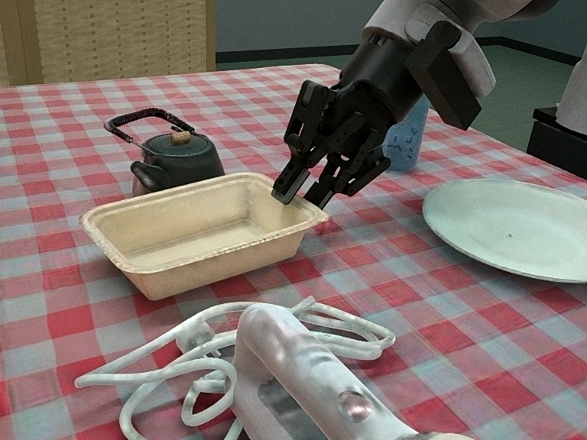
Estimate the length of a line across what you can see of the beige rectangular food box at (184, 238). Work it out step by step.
Actual span ≈ 18.6 cm
Opposite edges: (108, 257), (315, 206)
Span in pixels = √((315 - 108)² + (257 - 206)²) = 213 px
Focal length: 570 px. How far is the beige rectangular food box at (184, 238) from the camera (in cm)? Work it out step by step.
Distance from the camera = focal length × actual span / span in pixels = 570 × 18.6 / 213 = 49.8 cm
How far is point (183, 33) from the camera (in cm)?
138.7
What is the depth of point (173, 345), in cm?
41.5
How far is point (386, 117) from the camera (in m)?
0.54
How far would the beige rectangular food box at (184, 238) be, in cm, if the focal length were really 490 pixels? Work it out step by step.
Distance from the camera = focal length × actual span / span in pixels = 490 × 18.6 / 213 = 42.8 cm
